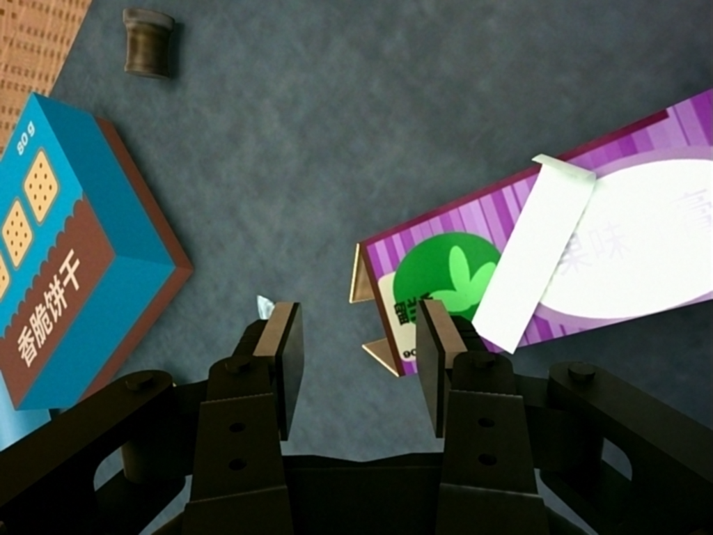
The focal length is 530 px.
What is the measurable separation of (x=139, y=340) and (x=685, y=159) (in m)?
0.330

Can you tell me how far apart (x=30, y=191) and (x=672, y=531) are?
1.216ft

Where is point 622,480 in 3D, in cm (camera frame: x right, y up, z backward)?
(5.2, -4.2, -10.4)

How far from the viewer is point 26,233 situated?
34.2 cm

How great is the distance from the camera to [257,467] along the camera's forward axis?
2.85 inches

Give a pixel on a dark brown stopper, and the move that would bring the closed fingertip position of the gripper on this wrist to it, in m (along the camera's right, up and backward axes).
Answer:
[156, 34], offset (-0.119, 0.158, -0.162)

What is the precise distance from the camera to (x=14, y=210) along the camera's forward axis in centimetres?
35.0

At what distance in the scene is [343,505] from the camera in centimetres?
7.3

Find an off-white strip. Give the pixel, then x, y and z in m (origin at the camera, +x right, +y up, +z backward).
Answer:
(561, 202), at (0.066, 0.021, -0.171)

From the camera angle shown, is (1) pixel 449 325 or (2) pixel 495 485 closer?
(2) pixel 495 485

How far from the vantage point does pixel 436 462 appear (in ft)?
0.274

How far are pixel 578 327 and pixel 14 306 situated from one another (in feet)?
1.151

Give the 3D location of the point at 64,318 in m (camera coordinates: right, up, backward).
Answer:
(-0.176, -0.030, -0.321)

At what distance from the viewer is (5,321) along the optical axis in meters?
0.363

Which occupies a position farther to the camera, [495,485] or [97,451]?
[97,451]

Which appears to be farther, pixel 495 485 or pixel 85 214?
pixel 85 214

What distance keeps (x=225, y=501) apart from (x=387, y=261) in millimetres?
152

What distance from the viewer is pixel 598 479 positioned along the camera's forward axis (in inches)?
4.12

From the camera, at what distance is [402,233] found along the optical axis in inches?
8.05
